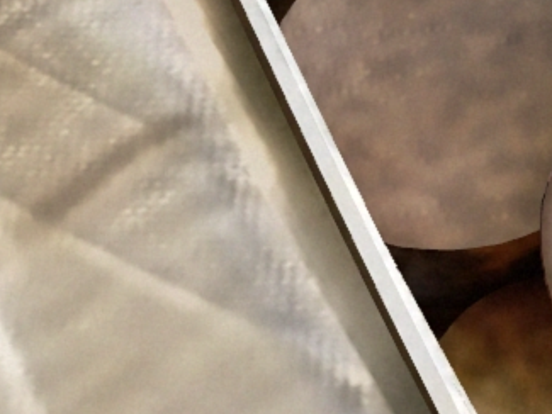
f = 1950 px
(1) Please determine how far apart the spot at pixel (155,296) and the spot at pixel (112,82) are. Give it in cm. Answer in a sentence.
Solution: The actual distance between the spot at pixel (155,296) and the spot at pixel (112,82) is close to 4.3 cm.
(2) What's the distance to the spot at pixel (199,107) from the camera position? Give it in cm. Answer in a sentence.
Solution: Relative to the camera, the spot at pixel (199,107) sits at a depth of 30.2 cm.
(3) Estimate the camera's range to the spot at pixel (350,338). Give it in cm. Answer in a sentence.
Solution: Along the camera's viewing axis, the spot at pixel (350,338) is 27.1 cm out.
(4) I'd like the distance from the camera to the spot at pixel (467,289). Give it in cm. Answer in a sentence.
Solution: Measured from the camera, the spot at pixel (467,289) is 32.2 cm away.
